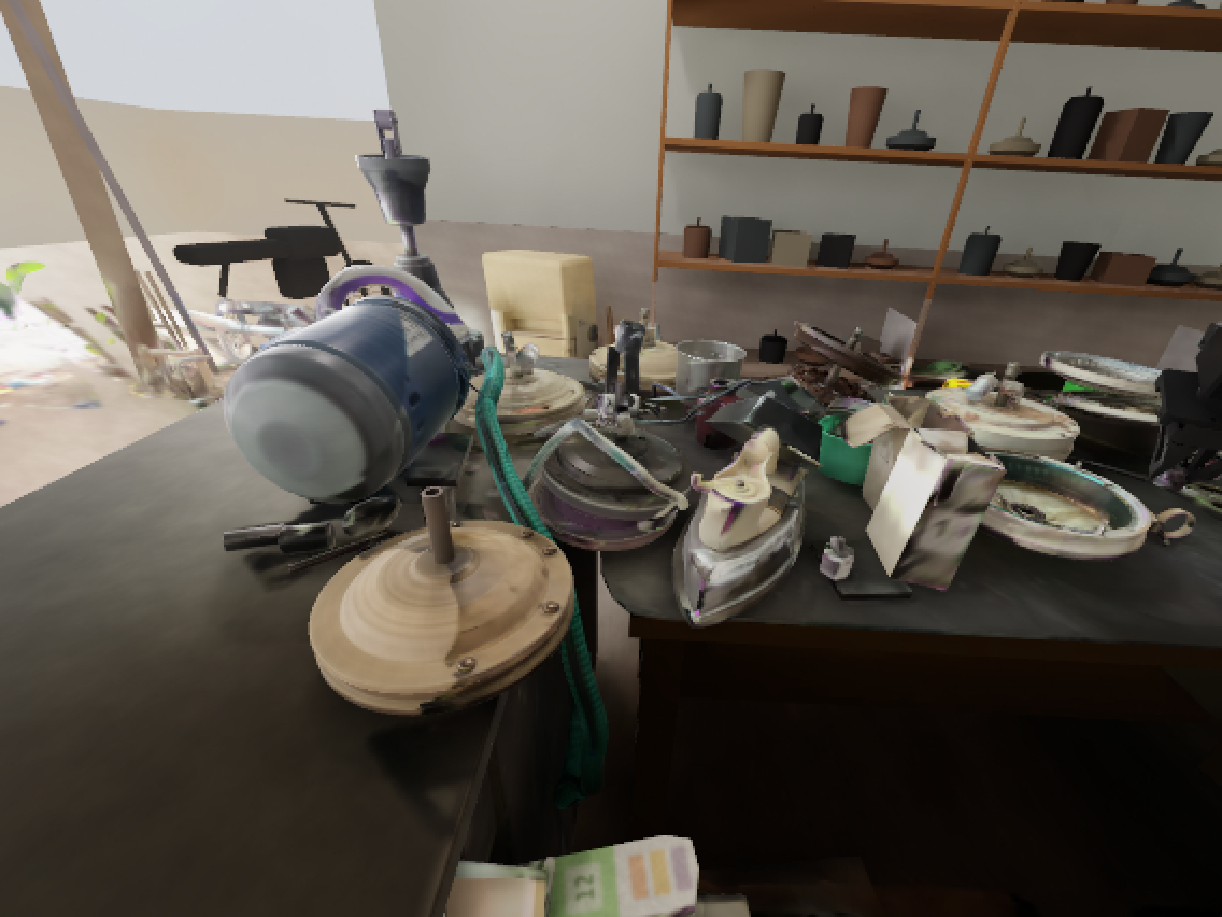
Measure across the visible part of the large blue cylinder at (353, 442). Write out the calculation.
Physical size ≈ 24.9 cm
Edges: (353, 301), (353, 550)
Size in pixels = 550 − 301 = 249 px
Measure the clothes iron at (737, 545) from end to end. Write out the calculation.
Physical size ≈ 19.2 cm
Edges: (719, 624), (766, 426)
Size in pixels = √((766 − 719)² + (624 − 426)²) = 204 px
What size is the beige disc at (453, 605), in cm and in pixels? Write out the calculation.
Physical size ≈ 18.2 cm
Edges: (352, 701), (533, 530)
Size in pixels = √((533 − 352)² + (701 − 530)²) = 249 px
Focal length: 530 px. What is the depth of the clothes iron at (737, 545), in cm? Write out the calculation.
Distance from the camera = focal length × physical size / size in pixels = 530 × 19.2 / 204 = 49.9 cm
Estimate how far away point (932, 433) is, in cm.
50.6
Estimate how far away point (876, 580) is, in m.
0.502
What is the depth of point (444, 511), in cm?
36.5
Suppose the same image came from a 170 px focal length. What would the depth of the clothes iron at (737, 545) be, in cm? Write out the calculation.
Distance from the camera = focal length × physical size / size in pixels = 170 × 19.2 / 204 = 16.0 cm
